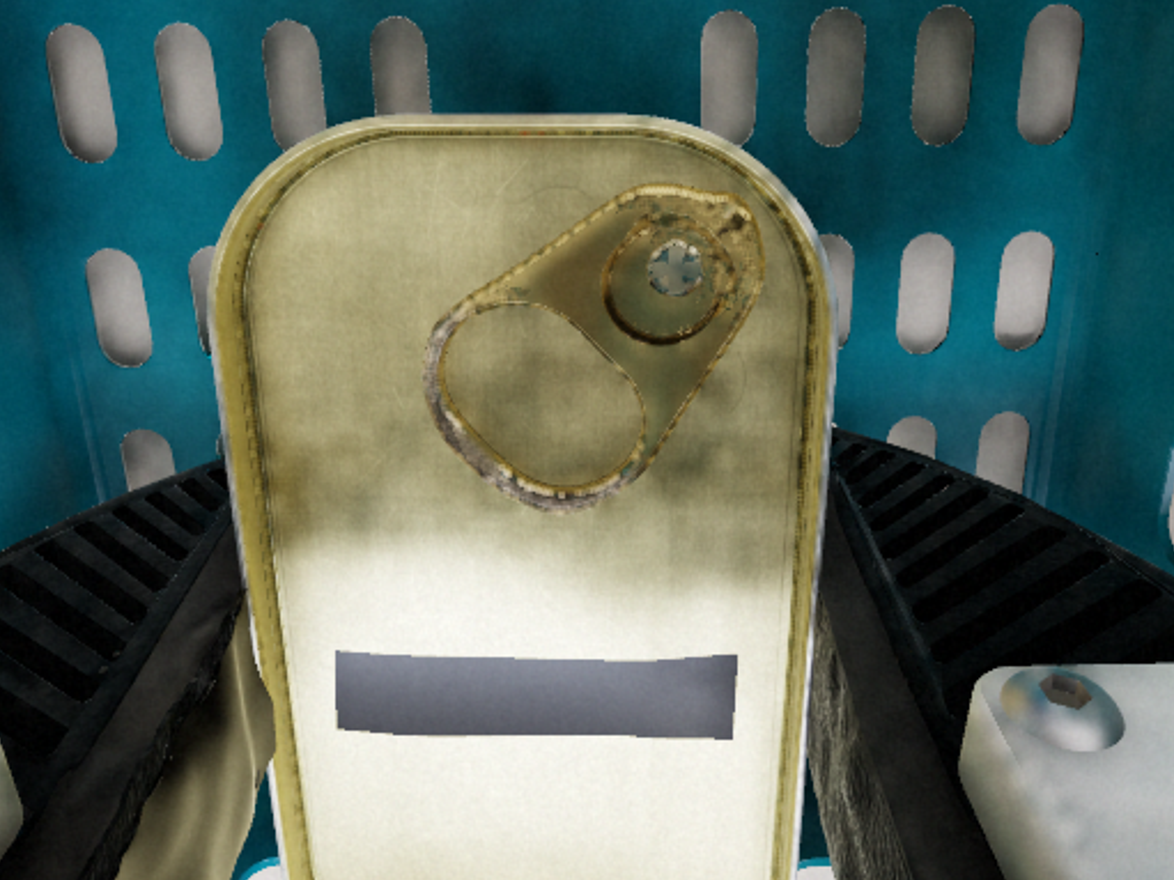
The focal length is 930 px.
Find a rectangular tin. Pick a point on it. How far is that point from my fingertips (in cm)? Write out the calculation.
Where the fingertips would meet: at (553, 504), depth ≈ 12.5 cm
Rectangular tin: at (504, 566), depth ≈ 9.2 cm
Ahead = object depth - fingertip depth = 9.2 - 12.5 = -3.3 cm
Right of the fingertips ≈ -0.3 cm
Down from the fingertips ≈ 0.1 cm
Total distance = √(ahead² + right² + down²) = √((-3.3)² + (-0.3)² + 0.1²) = 3.3 cm
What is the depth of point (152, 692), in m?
0.078
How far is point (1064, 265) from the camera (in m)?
0.167
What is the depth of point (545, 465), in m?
0.089
